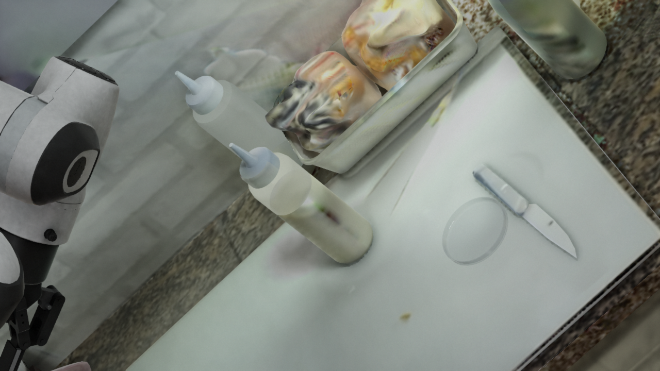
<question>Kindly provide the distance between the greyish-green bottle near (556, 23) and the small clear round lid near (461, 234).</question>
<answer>From the greyish-green bottle near (556, 23) to the small clear round lid near (461, 234) it is 0.24 m.</answer>
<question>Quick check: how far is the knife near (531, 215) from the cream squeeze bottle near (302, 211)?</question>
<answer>The 3D distance between the knife near (531, 215) and the cream squeeze bottle near (302, 211) comes to 0.24 m.</answer>
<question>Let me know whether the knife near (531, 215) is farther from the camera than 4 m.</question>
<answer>no</answer>
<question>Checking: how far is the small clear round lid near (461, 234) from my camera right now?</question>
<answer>The small clear round lid near (461, 234) lies at roughly 2.11 m from the camera.</answer>
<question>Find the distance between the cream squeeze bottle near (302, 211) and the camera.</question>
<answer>Relative to the camera, the cream squeeze bottle near (302, 211) sits at a depth of 2.12 m.</answer>
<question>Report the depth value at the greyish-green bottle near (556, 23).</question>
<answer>The z-distance from the camera to the greyish-green bottle near (556, 23) is 2.07 m.</answer>
